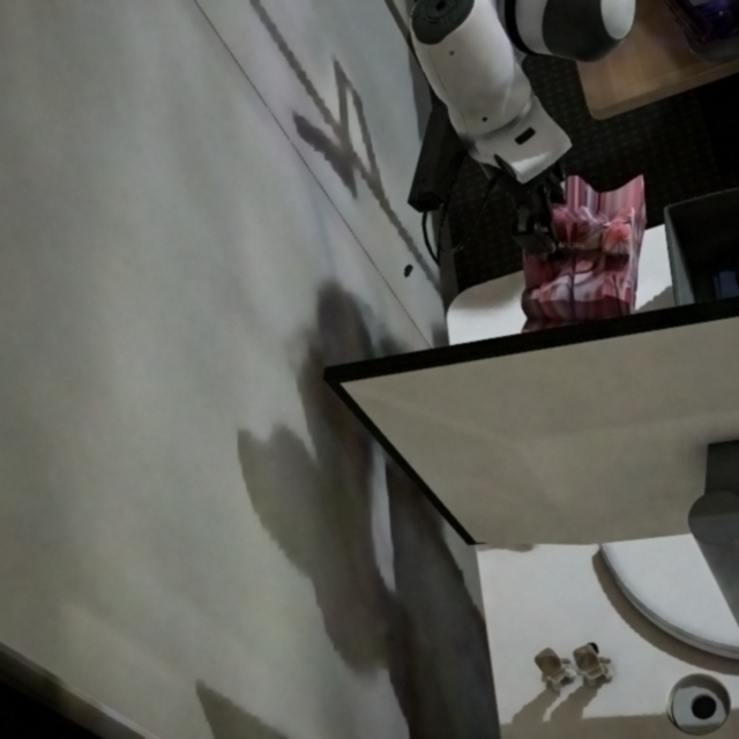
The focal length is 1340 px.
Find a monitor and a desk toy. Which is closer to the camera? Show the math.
Monitor: at (588, 395), depth: about 110.0 cm
Desk toy: at (553, 673), depth: about 146.0 cm
Depths: 110.0 < 146.0
Answer: monitor
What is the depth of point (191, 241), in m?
1.587
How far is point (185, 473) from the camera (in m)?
1.387
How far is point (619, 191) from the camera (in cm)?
155.3
